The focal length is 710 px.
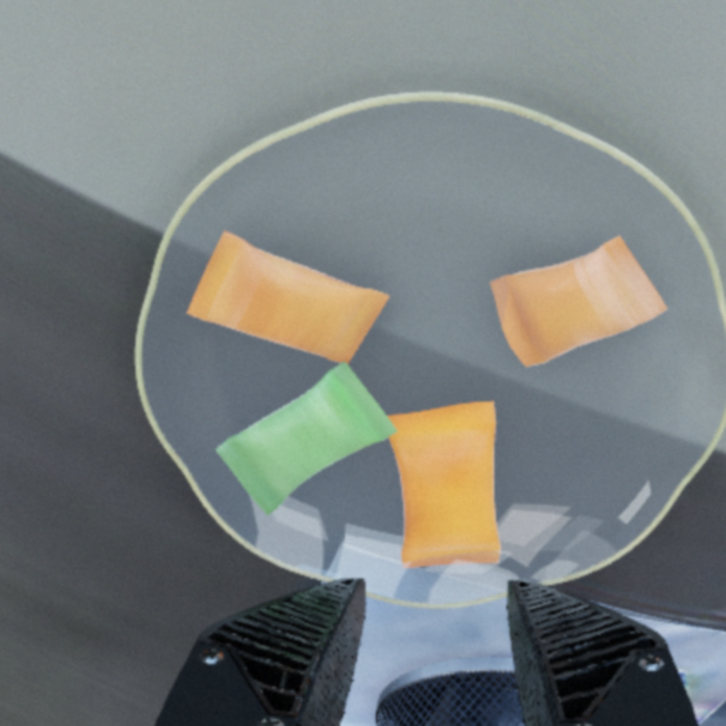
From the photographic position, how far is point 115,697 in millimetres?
332

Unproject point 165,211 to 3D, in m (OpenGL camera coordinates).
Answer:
(-0.055, 0.040, -0.190)

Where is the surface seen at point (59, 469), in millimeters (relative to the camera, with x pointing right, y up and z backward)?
(-111, -44, -248)

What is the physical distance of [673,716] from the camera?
10.8cm

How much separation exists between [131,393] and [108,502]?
5.4 cm

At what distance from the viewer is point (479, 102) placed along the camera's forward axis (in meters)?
0.137

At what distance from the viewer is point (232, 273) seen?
17.5cm

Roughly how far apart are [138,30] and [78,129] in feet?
0.112

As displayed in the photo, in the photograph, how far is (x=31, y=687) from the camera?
1.137 ft

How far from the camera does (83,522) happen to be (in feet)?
0.857

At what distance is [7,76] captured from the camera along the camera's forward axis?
0.576ft

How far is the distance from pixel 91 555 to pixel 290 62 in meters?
0.209

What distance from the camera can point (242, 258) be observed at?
0.173 meters
